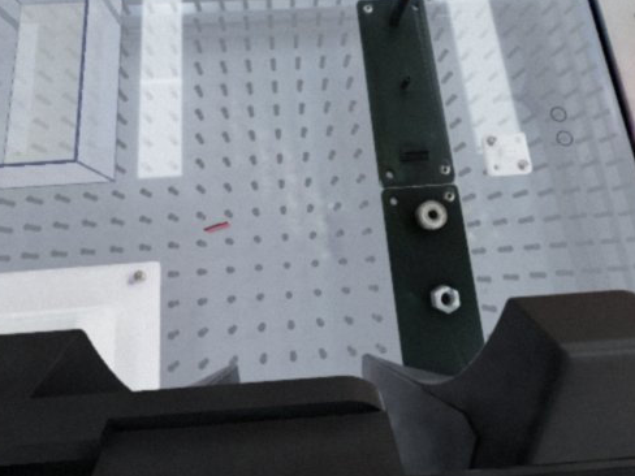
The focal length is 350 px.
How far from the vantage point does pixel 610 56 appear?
366 mm

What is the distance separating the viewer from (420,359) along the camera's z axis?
1.025 feet

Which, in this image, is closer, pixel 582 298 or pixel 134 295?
pixel 582 298

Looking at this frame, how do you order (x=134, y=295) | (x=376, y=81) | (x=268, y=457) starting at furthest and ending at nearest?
1. (x=376, y=81)
2. (x=134, y=295)
3. (x=268, y=457)

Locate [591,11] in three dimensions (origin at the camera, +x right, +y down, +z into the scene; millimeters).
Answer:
(299, -254, 377)

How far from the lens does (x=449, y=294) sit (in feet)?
0.992

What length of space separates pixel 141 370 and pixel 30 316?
91 mm

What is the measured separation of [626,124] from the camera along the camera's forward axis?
365mm

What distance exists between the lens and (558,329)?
0.161 ft

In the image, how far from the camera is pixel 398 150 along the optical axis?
32.5cm

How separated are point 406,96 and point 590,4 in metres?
0.250

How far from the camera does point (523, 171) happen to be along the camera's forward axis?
33.3cm

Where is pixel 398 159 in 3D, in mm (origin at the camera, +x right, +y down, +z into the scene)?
(73, -77, 325)

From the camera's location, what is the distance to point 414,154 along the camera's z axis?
1.071 feet

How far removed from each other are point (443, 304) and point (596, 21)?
1.181ft

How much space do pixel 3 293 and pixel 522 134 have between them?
0.479 m

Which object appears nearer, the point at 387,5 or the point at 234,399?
the point at 234,399

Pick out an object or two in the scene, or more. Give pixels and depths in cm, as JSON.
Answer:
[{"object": "dark rectangular plate", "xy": [396, 121], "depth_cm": 32.8}, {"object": "small white square plate", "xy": [493, 150], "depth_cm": 33.2}, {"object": "clear container", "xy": [29, 116], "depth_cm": 29.8}]
